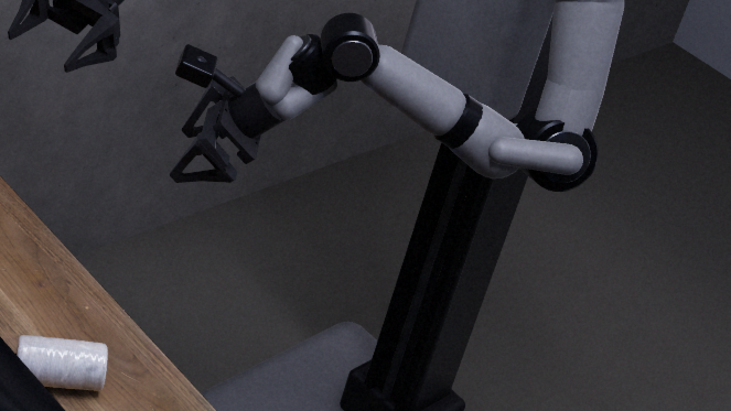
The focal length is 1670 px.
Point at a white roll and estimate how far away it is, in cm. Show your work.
Pixel: (84, 361)
Opposite edges: (58, 387), (63, 338)
Span in the image = sqrt((63 - 58)^2 + (387 - 338)^2) = 49 px
Actual span ≈ 5.2 cm
Distance = focal length * actual span / span in the image = 1670 * 5.2 / 49 = 177.2 cm
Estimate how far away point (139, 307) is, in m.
3.185
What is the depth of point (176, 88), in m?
3.184
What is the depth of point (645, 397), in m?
3.209
